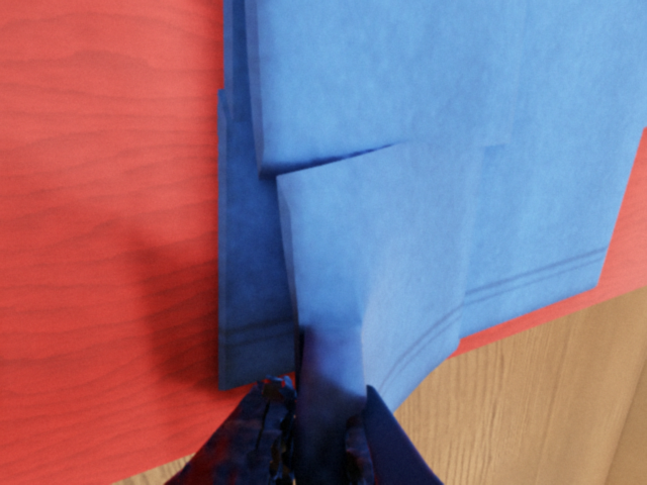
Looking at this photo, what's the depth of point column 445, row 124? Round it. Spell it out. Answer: Eleven centimetres
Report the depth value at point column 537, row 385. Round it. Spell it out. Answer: Forty-five centimetres
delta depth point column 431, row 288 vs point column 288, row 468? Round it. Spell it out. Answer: Five centimetres
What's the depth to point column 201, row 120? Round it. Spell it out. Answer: Ten centimetres
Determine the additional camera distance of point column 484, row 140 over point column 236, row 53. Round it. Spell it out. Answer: Three centimetres
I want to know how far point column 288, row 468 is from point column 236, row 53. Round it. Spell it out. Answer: Eight centimetres
